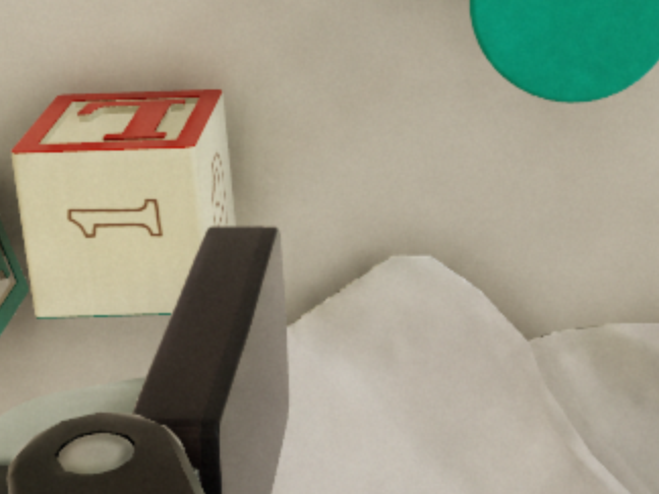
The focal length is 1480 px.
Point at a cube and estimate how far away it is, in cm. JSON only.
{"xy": [102, 226], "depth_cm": 24.1}
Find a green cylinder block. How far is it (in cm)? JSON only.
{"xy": [601, 23], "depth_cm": 19.8}
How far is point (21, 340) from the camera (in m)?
0.282
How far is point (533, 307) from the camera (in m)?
0.279
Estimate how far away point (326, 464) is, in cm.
28.4
